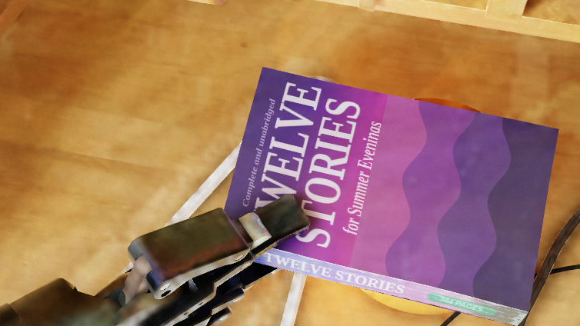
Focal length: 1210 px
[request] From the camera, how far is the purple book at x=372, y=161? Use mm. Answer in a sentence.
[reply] In this image, the depth of the purple book at x=372, y=161 is roughly 665 mm.
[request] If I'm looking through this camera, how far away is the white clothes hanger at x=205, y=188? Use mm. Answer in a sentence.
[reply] The white clothes hanger at x=205, y=188 lies at roughly 741 mm from the camera.
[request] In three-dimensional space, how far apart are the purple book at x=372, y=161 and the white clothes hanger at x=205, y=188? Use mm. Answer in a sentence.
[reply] The real-world distance between the purple book at x=372, y=161 and the white clothes hanger at x=205, y=188 is approximately 125 mm.
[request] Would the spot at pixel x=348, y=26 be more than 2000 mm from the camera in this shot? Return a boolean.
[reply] False
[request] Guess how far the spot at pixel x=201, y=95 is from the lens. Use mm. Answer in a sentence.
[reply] The spot at pixel x=201, y=95 is at a depth of 771 mm.
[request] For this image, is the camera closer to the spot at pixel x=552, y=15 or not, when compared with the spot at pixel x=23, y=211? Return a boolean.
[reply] True
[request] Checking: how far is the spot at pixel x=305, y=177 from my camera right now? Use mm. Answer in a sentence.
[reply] The spot at pixel x=305, y=177 sits 660 mm from the camera.
